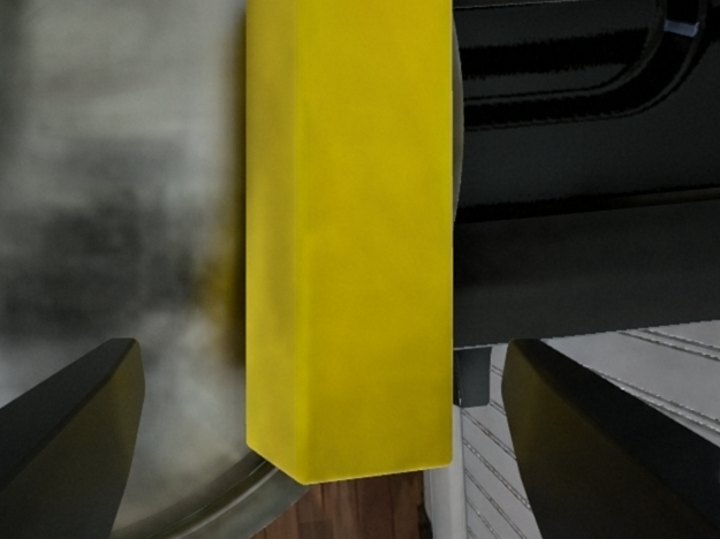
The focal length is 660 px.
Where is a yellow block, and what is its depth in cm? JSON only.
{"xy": [317, 136], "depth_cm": 9.7}
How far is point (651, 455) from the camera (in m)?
0.07
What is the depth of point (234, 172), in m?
0.12
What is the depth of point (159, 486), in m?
0.14
